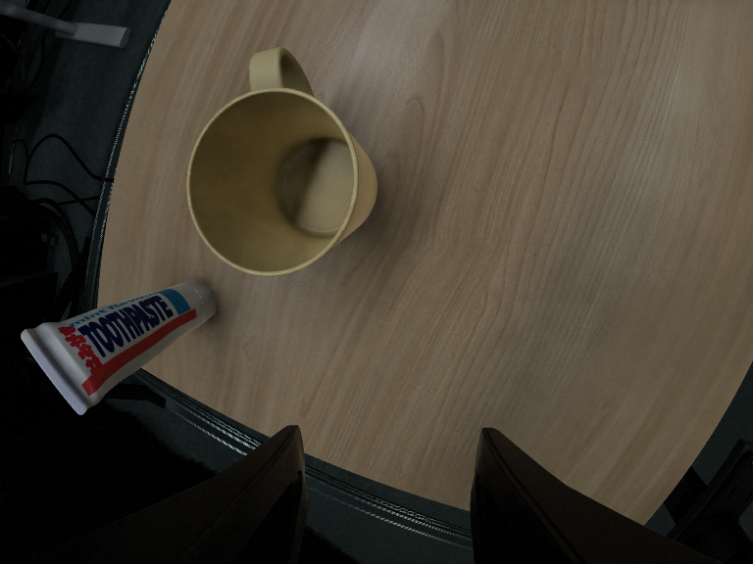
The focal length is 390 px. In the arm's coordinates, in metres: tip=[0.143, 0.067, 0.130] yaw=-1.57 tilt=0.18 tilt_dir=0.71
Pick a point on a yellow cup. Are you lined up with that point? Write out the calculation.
Yellow cup: at (276, 142)
Where the gripper would land: (422, 291)
Offset right in the image ~ -0.089 m
Offset up in the image ~ 0.100 m
Image right, in the arm's axes = (cos(yaw), sin(yaw)) = (cos(-1.57), sin(-1.57)) = (0.001, -1.000)
Image up, in the arm's axes = (-sin(yaw), cos(yaw)) = (1.000, 0.001)
Move = offset right * image right + offset up * image up = -0.089 * (0.001, -1.000) + 0.100 * (1.000, 0.001) = (0.100, 0.089) m
Target = tip + move = (0.143, 0.067) + (0.100, 0.089) = (0.243, 0.156) m
Distance to move = sqrt(0.100**2 + 0.089**2) = 0.134 m
Lined up (within 0.02 m)? 0.134 >= 0.02, so no
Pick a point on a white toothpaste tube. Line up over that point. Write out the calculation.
White toothpaste tube: at (128, 342)
Where the gripper would land: (422, 291)
Offset right in the image ~ -0.163 m
Offset up in the image ~ -0.013 m
Image right, in the arm's axes = (cos(yaw), sin(yaw)) = (cos(-1.57), sin(-1.57)) = (0.001, -1.000)
Image up, in the arm's axes = (-sin(yaw), cos(yaw)) = (1.000, 0.001)
Move = offset right * image right + offset up * image up = -0.163 * (0.001, -1.000) + (-0.013) * (1.000, 0.001) = (-0.013, 0.163) m
Target = tip + move = (0.143, 0.067) + (-0.013, 0.163) = (0.130, 0.230) m
Distance to move = sqrt((-0.013)**2 + 0.163**2) = 0.164 m
Lined up already (within 0.02 m)? 0.164 >= 0.02, so no
